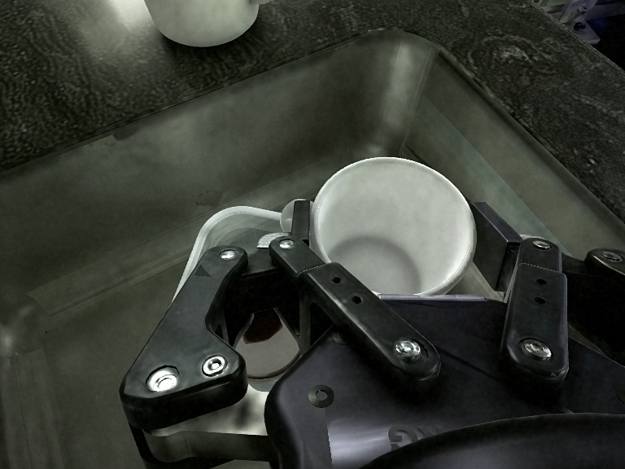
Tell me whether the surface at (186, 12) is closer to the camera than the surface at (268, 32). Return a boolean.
True
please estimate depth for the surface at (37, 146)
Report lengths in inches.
8.2 in
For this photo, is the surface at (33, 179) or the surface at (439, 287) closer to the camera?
The surface at (439, 287)
